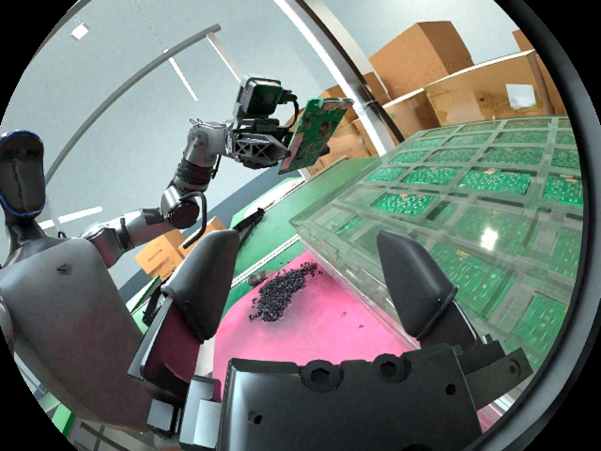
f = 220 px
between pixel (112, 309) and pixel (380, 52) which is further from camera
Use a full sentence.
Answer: In terms of distance to the camera, between pixel (112, 309) and pixel (380, 52) the larger belongs to pixel (380, 52).
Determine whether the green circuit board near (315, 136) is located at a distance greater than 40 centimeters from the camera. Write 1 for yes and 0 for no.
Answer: 0
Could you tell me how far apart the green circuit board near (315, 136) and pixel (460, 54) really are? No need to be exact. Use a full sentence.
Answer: The estimated distance from pixel (460, 54) to the green circuit board near (315, 136) is 174 centimeters.
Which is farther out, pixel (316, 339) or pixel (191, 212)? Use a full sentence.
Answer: As for pixel (316, 339) and pixel (191, 212), the farther away is pixel (191, 212).
